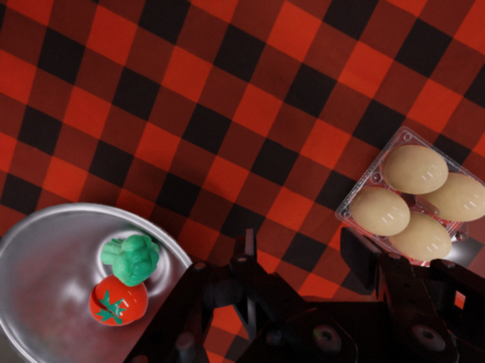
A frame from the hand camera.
**Question:** alignment move for the red tomato toy at column 118, row 300? Measure in cm. Round it.
**Answer:** 17 cm to the left, 10 cm down

**Question:** Approach-axis distance from fingertips to the red tomato toy at column 118, row 300, please. Measure in cm. Round it.
**Answer:** 6 cm

**Question:** For alignment with the green broccoli toy at column 135, row 261, is a rightward move of the end effector required? (yes/no)
**Answer:** no

**Question:** Estimate the distance between the fingertips and the egg at column 397, row 165. Measure in cm. Round it.
**Answer:** 12 cm

**Question:** Give the distance from the end effector fingertips to pixel column 173, row 259. Measure in cm. Round it.
**Answer:** 18 cm

